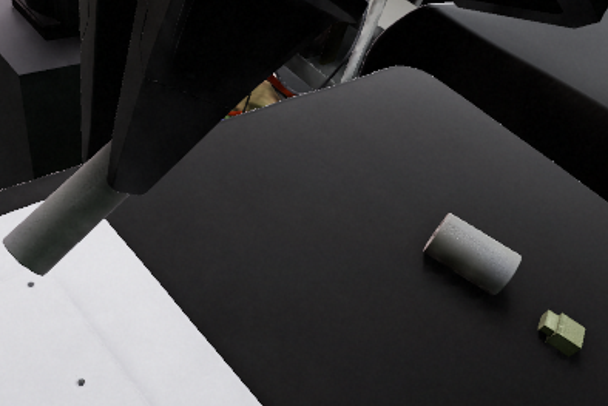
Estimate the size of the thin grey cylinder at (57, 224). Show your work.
True span ≈ 3.2 cm
Edge pixels: (17, 262), (106, 181)
Span in the image = √((106 − 17)² + (262 − 181)²) = 120 px
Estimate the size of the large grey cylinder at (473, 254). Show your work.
True span ≈ 5.9 cm
Edge pixels: (435, 230), (510, 278)
Span in the image = √((510 − 435)² + (278 − 230)²) = 89 px
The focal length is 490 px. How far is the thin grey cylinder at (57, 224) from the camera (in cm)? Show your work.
Distance from the camera = focal length × true span / span in the image = 490 × 3.2 / 120 = 13.1 cm
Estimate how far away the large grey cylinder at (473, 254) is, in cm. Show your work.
Distance from the camera = focal length × true span / span in the image = 490 × 5.9 / 89 = 32.5 cm
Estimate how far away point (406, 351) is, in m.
0.30
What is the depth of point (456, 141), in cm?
48.1
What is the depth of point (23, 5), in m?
0.42
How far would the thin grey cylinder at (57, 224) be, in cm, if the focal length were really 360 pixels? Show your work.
Distance from the camera = focal length × true span / span in the image = 360 × 3.2 / 120 = 9.6 cm
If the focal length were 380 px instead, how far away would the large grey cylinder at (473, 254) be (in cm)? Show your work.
Distance from the camera = focal length × true span / span in the image = 380 × 5.9 / 89 = 25.2 cm
